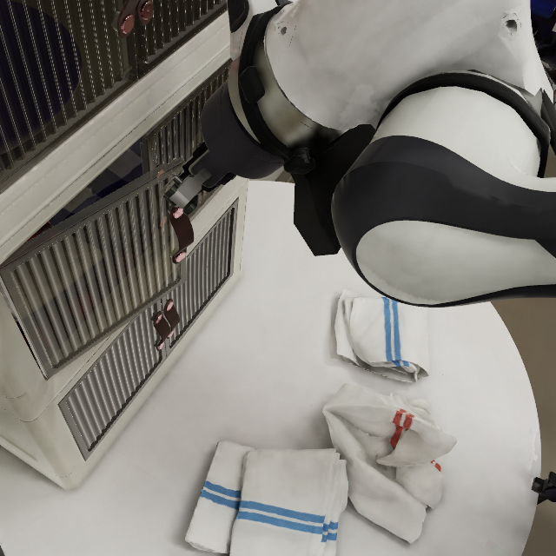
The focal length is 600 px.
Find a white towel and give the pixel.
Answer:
(407, 473)

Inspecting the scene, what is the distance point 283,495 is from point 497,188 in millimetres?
686

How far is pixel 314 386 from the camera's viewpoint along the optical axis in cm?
101.3

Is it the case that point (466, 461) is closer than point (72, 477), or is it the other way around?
point (72, 477)

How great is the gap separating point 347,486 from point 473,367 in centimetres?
33.9

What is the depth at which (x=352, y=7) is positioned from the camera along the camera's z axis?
313mm

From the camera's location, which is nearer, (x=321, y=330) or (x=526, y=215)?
(x=526, y=215)

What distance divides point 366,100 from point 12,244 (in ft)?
0.987

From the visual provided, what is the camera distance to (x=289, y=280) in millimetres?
1130

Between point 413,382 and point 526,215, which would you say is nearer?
point 526,215

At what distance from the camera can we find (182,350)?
3.338 ft

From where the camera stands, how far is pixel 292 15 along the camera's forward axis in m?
0.359

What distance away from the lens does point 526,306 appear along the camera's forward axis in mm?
2083

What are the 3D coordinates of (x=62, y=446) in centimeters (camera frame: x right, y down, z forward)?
(-27.2, 21.3, 76.1)

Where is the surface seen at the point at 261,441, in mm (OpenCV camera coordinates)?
(-27, 257, 949)

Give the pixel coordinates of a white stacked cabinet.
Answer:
(125, 360)

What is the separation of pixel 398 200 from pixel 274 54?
13.7 centimetres

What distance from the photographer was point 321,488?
0.870m

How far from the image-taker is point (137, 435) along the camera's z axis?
93.4cm
